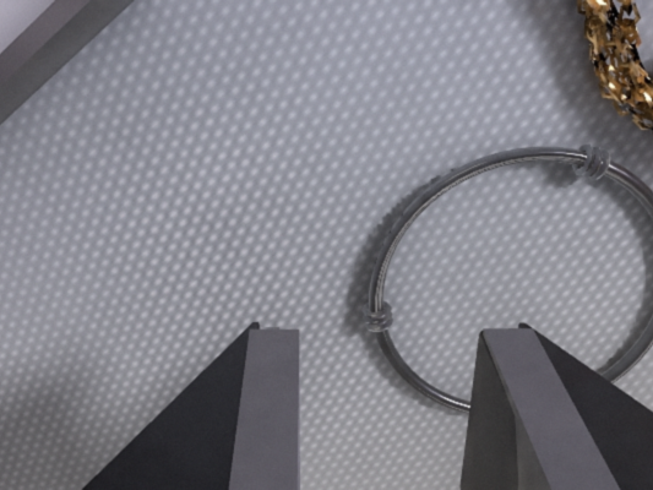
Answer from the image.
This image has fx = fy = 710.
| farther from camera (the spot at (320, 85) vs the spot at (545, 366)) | spot at (320, 85) |
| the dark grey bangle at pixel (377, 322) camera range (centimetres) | 12.4 |
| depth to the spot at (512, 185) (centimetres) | 12.0 |
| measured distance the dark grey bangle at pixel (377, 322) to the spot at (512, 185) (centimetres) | 3.3 |
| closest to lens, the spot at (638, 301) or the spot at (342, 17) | spot at (342, 17) |
